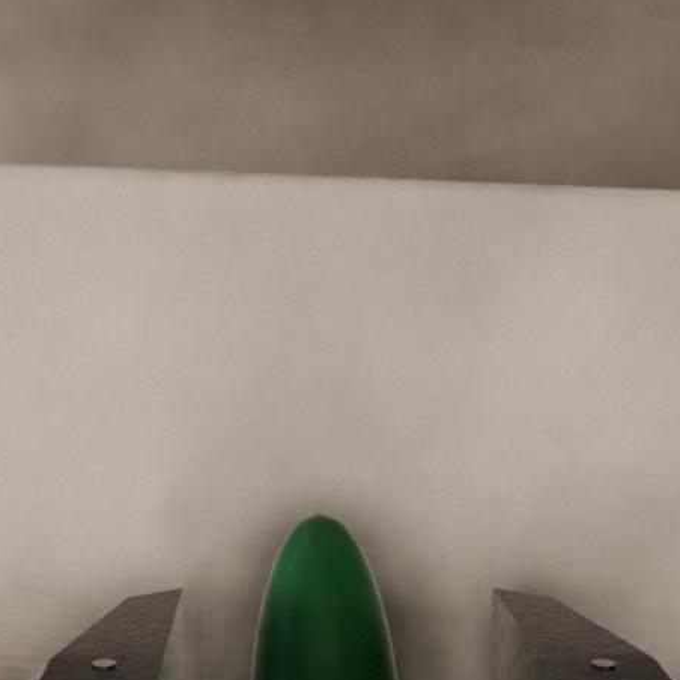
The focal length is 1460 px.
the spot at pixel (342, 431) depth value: 19.8 cm.
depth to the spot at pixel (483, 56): 79.4 cm.
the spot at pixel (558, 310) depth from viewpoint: 19.9 cm.
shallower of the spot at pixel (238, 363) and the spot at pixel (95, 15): The spot at pixel (238, 363).
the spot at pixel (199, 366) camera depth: 19.6 cm.
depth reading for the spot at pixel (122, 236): 19.4 cm.
